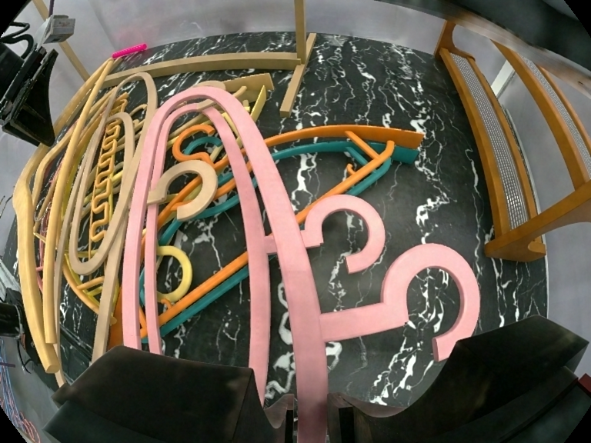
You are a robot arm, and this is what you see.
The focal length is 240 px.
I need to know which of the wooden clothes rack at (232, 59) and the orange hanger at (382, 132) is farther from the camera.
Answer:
I think the wooden clothes rack.
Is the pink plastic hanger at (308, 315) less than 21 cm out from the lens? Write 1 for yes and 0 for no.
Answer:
1
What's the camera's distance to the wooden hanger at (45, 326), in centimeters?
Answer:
Looks like 8.6 cm.
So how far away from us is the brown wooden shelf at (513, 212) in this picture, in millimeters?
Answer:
Close to 221 mm.
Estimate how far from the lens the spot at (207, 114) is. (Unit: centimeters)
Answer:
I'd estimate 26.4 cm.
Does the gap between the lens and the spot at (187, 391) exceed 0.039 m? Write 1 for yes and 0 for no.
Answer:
0
